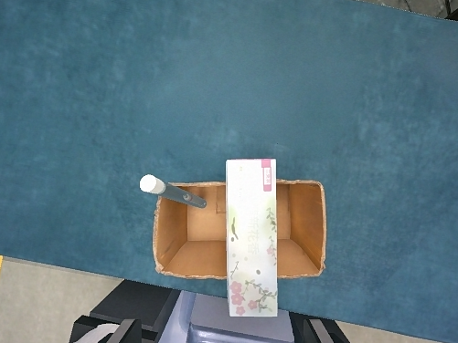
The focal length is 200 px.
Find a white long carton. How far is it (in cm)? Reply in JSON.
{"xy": [243, 212], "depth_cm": 24.0}
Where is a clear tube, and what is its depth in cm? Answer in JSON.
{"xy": [183, 194], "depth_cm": 30.3}
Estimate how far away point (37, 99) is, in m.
0.444
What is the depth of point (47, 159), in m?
0.441
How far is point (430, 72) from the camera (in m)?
0.451
